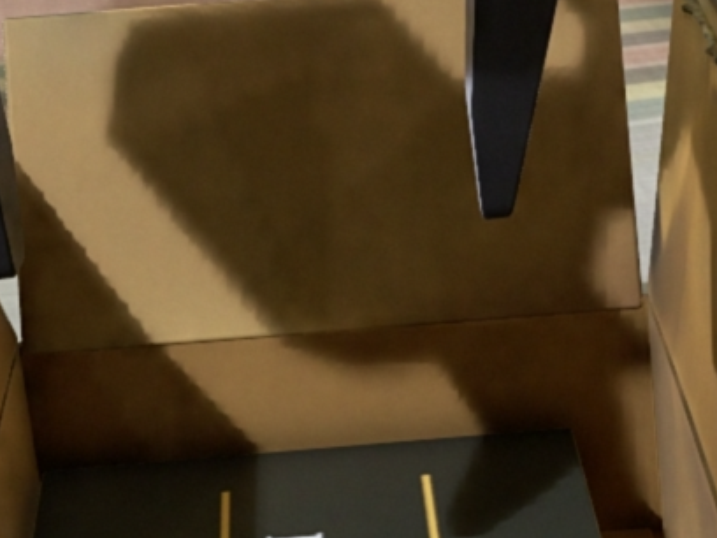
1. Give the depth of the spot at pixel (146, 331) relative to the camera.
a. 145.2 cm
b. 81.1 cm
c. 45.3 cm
c. 45.3 cm
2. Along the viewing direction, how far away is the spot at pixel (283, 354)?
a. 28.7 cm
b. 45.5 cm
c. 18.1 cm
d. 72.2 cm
b. 45.5 cm
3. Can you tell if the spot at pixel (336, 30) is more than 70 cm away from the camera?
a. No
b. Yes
a. No
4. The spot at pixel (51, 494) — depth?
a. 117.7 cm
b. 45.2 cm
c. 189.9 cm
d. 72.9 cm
b. 45.2 cm
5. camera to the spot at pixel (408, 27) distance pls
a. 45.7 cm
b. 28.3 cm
a. 45.7 cm
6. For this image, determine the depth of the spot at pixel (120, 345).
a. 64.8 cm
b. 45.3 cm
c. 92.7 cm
b. 45.3 cm
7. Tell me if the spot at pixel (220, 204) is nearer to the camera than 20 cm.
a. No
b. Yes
a. No
